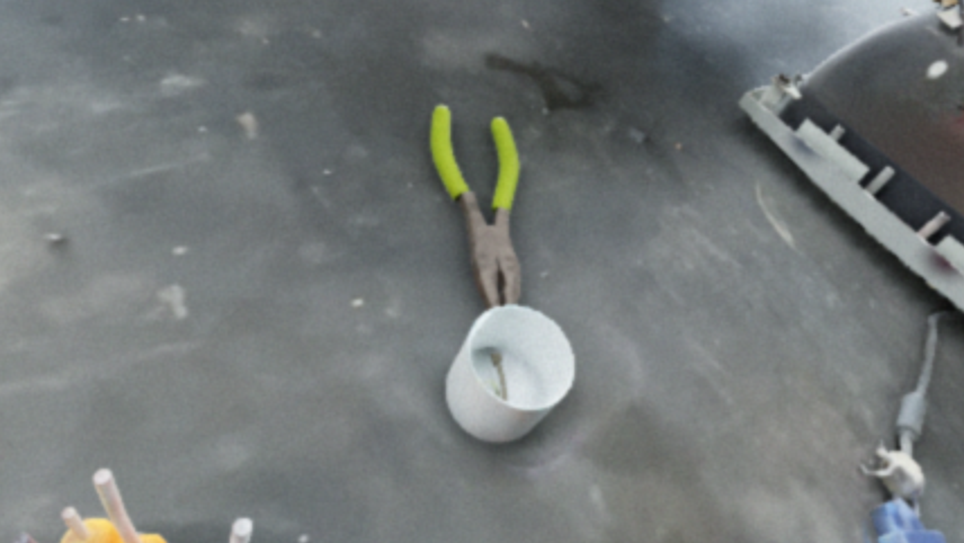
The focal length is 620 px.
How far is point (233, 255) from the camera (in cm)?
30.6
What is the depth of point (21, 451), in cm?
22.9
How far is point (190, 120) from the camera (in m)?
0.347
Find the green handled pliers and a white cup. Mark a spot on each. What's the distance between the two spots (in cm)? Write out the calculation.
Green handled pliers: at (496, 248), depth ≈ 35.2 cm
White cup: at (471, 406), depth ≈ 27.5 cm
Gap in the image plane ≈ 6.7 cm
Depth gap = 35.2 − 27.5 = 7.7 cm
Straight-line distance = √(gap in the image plane² + depth gap²) = √(6.7² + 7.7²) = 10.2 cm
